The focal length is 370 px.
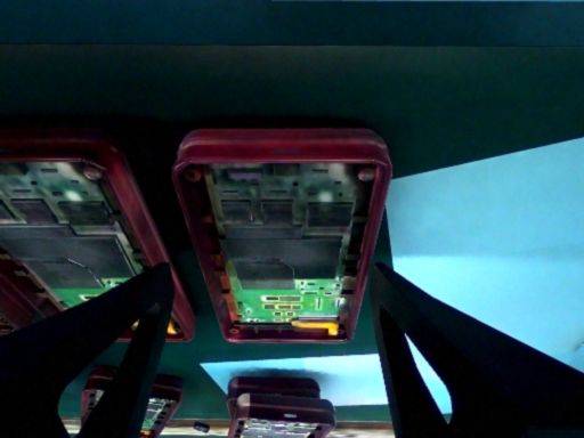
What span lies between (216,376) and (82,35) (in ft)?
0.669

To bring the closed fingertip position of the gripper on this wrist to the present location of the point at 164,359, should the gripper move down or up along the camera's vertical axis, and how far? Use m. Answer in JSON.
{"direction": "down", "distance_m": 0.063}

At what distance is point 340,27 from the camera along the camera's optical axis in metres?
0.094

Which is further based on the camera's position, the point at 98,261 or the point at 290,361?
the point at 290,361

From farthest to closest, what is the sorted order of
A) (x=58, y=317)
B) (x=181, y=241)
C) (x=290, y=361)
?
(x=290, y=361)
(x=181, y=241)
(x=58, y=317)

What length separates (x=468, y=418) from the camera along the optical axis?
0.064 metres

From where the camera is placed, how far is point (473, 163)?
0.109 meters

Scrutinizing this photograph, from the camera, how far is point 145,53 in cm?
8.8

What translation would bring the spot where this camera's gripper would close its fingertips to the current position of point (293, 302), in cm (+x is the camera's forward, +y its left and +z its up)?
(1.9, -0.8, -1.4)

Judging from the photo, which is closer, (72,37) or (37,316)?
(72,37)

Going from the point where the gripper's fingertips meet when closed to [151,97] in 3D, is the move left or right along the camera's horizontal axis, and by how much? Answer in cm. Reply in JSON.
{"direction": "left", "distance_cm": 3.0}

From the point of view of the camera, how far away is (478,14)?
0.329 ft

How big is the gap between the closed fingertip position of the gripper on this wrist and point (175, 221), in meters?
0.039

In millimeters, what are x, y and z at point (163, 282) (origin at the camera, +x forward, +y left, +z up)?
(120, 42, -21)

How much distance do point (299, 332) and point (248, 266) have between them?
0.056 m

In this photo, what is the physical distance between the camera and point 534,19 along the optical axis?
0.097 meters

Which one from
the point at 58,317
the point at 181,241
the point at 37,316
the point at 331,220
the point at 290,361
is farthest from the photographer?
the point at 290,361

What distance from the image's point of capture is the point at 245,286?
0.454ft

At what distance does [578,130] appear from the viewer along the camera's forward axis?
0.102 m

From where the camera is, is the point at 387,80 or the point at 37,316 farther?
the point at 37,316

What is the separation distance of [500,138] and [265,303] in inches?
3.97

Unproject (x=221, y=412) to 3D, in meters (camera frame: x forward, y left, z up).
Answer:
(0.293, 0.055, -0.153)

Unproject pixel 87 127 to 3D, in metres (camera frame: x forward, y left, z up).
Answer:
(0.103, 0.057, 0.026)

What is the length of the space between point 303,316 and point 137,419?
0.242ft

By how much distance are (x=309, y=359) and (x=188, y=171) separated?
15.3cm

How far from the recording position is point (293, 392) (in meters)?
0.224

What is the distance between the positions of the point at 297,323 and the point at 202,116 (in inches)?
3.80
